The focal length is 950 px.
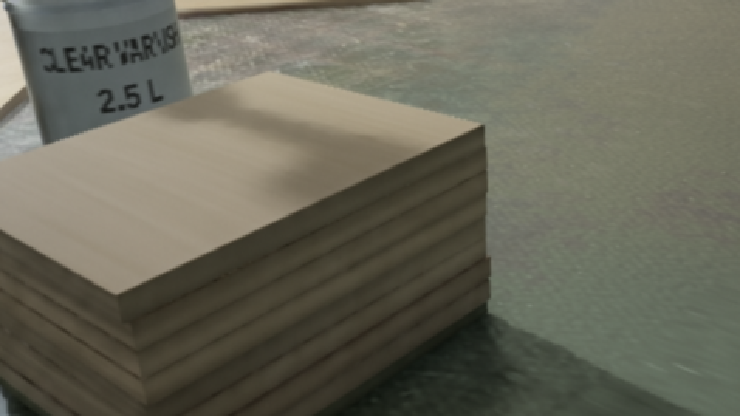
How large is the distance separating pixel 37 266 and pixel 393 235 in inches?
7.16

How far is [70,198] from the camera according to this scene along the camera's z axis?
0.507 metres

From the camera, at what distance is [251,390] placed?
0.479 m

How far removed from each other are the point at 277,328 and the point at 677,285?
29.2cm

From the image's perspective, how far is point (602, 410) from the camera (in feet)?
1.686

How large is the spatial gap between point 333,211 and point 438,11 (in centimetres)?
94.5

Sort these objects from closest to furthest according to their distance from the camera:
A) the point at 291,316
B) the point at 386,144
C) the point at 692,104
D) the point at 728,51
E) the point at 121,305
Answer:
the point at 121,305 → the point at 291,316 → the point at 386,144 → the point at 692,104 → the point at 728,51

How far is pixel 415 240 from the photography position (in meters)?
0.539

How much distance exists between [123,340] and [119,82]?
1.621ft

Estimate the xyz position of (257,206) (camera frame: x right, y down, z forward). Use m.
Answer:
(-0.055, -0.001, 0.477)

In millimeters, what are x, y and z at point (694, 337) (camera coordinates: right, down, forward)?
(198, 79, 567)

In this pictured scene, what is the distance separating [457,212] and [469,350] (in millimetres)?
88

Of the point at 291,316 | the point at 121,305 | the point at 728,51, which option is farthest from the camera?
the point at 728,51

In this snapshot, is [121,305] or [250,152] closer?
[121,305]

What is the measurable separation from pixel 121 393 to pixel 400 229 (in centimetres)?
17.0

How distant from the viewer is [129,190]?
1.672ft

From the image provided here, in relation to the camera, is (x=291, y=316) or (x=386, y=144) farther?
(x=386, y=144)

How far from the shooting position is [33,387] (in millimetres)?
542

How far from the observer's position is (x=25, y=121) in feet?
3.502

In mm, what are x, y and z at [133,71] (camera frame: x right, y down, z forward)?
(-212, -122, 879)

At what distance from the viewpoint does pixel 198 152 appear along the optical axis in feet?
1.813

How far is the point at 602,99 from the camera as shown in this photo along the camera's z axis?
0.974 metres

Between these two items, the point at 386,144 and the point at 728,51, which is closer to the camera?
the point at 386,144
